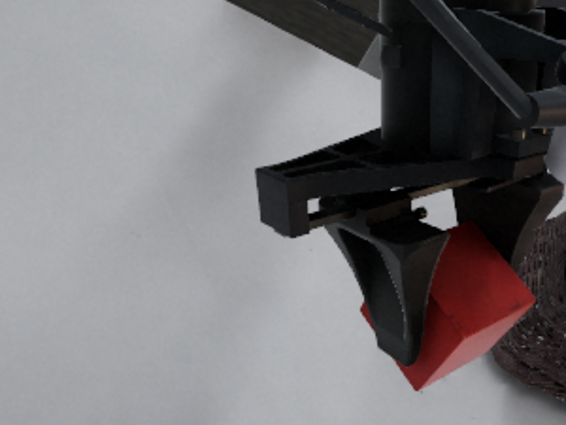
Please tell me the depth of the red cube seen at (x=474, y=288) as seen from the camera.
roughly 23.3 centimetres
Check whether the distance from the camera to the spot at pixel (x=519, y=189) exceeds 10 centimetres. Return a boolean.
true
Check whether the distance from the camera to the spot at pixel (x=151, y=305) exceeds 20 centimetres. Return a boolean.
true
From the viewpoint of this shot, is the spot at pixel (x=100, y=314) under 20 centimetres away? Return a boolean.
false
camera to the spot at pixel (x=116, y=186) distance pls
roughly 46.2 centimetres
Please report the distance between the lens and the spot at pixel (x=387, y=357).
roughly 41.0 centimetres
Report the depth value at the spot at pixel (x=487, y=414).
roughly 39.5 centimetres
